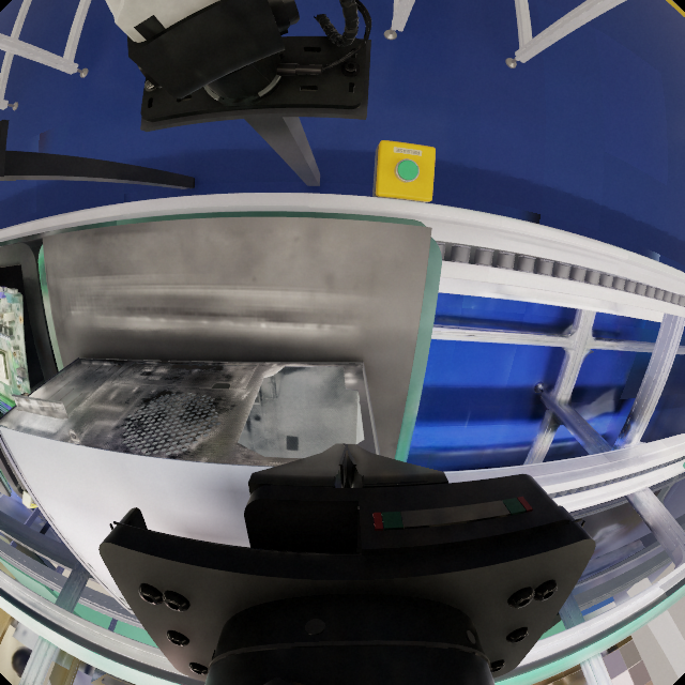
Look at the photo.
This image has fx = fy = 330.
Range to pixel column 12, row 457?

It's 7.5 in away.

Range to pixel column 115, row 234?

It's 10.7 in away.

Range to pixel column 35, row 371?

It's 15.8 in away.

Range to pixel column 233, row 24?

It's 3.7 in away.

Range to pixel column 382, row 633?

It's 1.4 in away.

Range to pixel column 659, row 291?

It's 17.6 in away.

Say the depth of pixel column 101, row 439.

It's about 7.6 in away.

